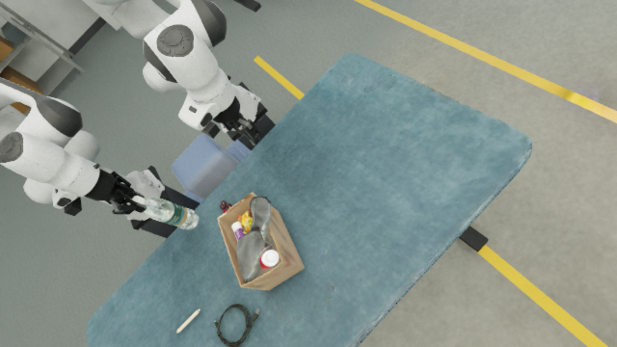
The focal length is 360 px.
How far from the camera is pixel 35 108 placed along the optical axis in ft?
2.665

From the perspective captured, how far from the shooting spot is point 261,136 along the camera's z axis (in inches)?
55.04

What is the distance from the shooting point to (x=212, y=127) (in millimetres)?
767

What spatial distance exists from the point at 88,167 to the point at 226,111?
1.156 ft

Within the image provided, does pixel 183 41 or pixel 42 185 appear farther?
pixel 42 185

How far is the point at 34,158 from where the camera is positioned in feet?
2.410

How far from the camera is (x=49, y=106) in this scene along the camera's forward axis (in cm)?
80.5

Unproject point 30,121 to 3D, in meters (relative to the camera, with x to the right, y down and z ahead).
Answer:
(-0.617, -0.114, 0.801)

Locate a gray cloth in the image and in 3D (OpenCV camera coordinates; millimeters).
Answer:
(250, 245), at (-153, 189, 949)

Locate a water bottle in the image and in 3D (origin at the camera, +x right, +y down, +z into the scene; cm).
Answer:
[153, 206], at (-43.4, 9.3, 101.3)

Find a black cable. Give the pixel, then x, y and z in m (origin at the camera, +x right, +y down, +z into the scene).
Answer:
(254,315), at (-0.151, 0.400, 1.017)

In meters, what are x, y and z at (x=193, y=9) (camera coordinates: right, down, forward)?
(-0.229, -0.327, 0.718)

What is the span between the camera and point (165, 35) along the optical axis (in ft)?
2.128

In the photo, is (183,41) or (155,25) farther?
(155,25)

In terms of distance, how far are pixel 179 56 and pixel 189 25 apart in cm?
11.3

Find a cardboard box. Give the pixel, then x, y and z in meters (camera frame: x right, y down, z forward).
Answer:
[275, 278], at (-0.089, 0.279, 0.964)

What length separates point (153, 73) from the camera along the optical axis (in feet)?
3.449

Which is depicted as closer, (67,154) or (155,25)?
(67,154)

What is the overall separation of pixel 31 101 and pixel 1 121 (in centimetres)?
31.5

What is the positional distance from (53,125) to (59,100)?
0.064m

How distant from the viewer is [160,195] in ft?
4.487
